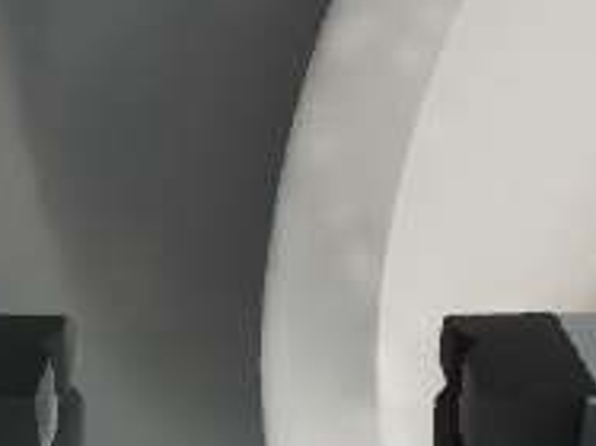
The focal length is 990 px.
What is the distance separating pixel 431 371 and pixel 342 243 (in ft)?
0.263

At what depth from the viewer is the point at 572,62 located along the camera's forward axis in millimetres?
164

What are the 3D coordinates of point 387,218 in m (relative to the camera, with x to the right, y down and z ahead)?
(0.008, 0.000, 0.094)

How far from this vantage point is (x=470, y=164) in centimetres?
15.9

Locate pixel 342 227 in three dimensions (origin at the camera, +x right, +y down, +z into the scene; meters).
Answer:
(0.004, 0.001, 0.091)

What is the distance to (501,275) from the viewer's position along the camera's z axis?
17.3cm

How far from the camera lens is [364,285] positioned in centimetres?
9.5

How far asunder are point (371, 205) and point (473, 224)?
7.6 cm

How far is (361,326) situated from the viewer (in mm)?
96

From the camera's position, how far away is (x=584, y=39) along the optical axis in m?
0.164

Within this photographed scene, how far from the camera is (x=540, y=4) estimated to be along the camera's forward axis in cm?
15.6

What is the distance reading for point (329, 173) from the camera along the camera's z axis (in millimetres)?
88

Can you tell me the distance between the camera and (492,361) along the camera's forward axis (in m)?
0.082

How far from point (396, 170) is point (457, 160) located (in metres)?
0.066

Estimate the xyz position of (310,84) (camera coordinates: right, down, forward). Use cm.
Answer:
(0.1, -1.2, 8.6)
